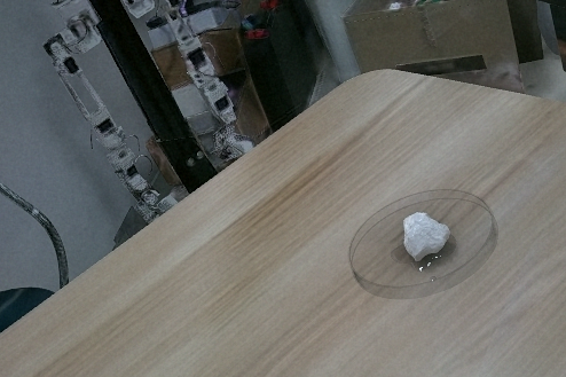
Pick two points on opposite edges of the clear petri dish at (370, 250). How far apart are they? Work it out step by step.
True span: about 9.4 cm
Edges: (350, 268), (496, 219)
Span in pixels = sqrt((496 - 350)^2 + (268 - 219)^2) = 154 px
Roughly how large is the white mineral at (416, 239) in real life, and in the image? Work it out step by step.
True span: about 2.4 cm
Edges: (406, 250), (435, 221)
Span in pixels = sqrt((435 - 406)^2 + (250 - 221)^2) = 41 px
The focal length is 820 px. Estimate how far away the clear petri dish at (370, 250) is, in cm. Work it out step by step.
Depth = focal length * true span / span in pixels = 820 * 9.4 / 154 = 50.1 cm
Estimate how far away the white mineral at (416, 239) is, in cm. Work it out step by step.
Depth = focal length * true span / span in pixels = 820 * 2.4 / 41 = 48.0 cm
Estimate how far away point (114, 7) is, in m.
1.813
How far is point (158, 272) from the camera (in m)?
0.582
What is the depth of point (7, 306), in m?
1.228
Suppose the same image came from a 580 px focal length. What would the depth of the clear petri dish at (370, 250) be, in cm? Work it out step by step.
Depth = focal length * true span / span in pixels = 580 * 9.4 / 154 = 35.4 cm
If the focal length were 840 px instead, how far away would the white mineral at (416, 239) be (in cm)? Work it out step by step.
Depth = focal length * true span / span in pixels = 840 * 2.4 / 41 = 49.2 cm
